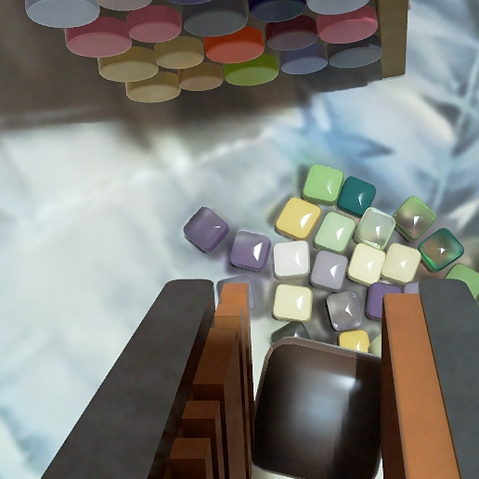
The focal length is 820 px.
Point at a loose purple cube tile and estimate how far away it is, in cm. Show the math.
Pixel: (252, 252)
Edge pixels: (232, 246), (269, 255)
Span in pixels = √((269 − 232)² + (255 − 246)²) = 38 px
Real span ≈ 1.2 cm
Distance from the camera = focal length × real span ÷ span in pixels = 820 × 1.2 ÷ 38 = 25.9 cm
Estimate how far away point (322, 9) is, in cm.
20.2
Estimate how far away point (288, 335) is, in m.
0.249
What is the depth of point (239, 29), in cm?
20.6
